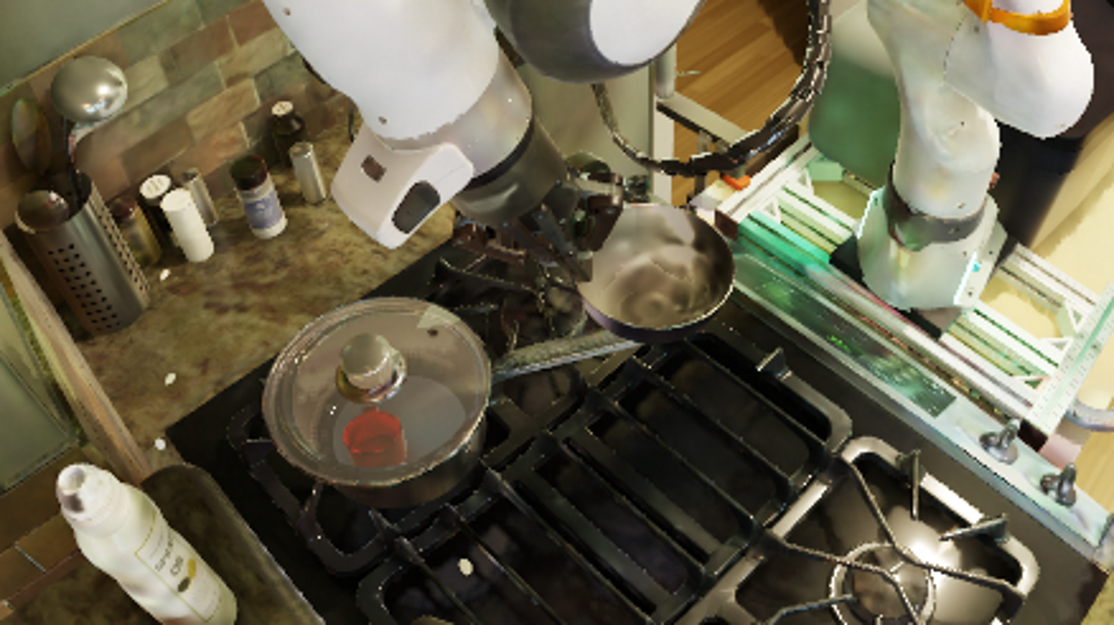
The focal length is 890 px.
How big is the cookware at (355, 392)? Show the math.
Real span: about 18.9 cm
Edges: (265, 392), (490, 392)
Span in the image = 490 - 265 = 225 px
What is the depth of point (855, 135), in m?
1.097
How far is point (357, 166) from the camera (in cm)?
51.5
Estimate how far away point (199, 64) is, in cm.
103.3
